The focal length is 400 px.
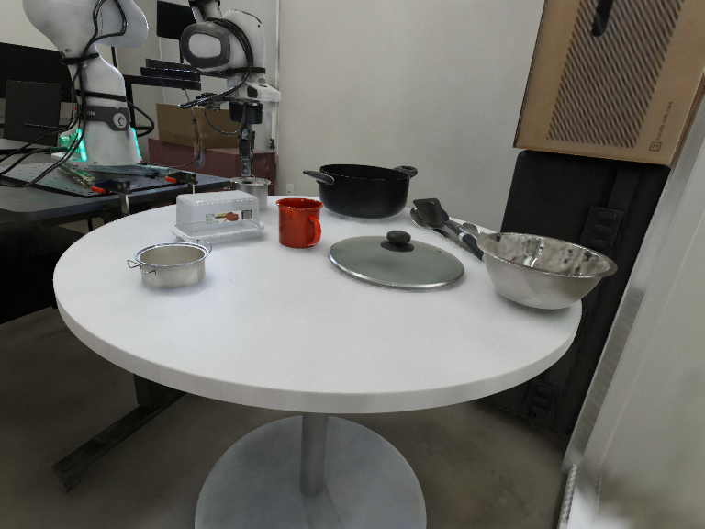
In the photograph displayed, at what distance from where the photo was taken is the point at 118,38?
960mm

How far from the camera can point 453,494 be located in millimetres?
1121

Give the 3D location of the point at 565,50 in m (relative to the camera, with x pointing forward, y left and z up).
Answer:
(0.948, -0.509, 0.511)

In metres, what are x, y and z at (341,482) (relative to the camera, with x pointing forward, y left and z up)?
(1.095, 0.032, -0.600)

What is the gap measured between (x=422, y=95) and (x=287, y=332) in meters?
1.754

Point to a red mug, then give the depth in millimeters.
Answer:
(296, 221), 739 millimeters

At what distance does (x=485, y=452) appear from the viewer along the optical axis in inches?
50.18

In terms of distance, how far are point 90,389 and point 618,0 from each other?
188.4 cm

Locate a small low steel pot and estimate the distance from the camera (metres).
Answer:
[157, 270], 0.550 metres

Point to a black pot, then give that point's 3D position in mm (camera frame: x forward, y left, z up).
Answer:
(387,192), at (979, -87, 177)

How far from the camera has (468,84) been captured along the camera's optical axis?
179.5 cm

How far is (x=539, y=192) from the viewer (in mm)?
1145

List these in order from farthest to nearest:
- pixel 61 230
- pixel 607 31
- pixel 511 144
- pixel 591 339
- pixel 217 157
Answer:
pixel 217 157 → pixel 511 144 → pixel 61 230 → pixel 591 339 → pixel 607 31

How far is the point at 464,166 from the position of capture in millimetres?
1897

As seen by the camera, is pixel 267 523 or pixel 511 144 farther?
pixel 511 144

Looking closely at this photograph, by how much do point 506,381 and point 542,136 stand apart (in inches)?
31.62

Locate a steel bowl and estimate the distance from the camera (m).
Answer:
(541,273), 0.544 m

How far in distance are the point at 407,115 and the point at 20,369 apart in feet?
6.393

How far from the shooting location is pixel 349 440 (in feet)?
4.088

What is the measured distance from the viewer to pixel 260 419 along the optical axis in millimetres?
1327

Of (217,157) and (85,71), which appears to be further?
(217,157)
